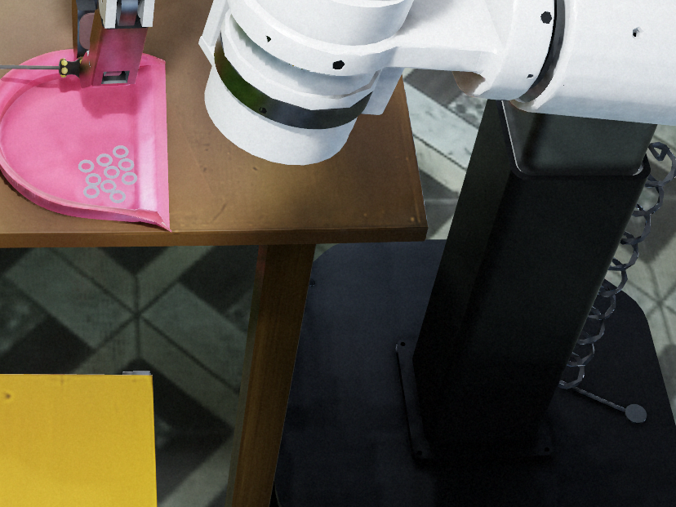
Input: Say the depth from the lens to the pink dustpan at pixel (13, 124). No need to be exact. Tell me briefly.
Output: 130 centimetres or so.
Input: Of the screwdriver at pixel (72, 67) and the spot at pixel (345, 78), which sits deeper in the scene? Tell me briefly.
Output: It's the screwdriver at pixel (72, 67).
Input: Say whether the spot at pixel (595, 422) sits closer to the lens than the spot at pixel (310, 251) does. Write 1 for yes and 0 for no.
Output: 0
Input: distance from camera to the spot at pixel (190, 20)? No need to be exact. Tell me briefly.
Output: The depth is 140 centimetres.
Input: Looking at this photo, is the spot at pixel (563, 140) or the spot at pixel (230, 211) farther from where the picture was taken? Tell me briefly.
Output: The spot at pixel (563, 140) lies farther out.
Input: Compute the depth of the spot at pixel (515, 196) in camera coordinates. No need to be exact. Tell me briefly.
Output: The depth is 156 centimetres.
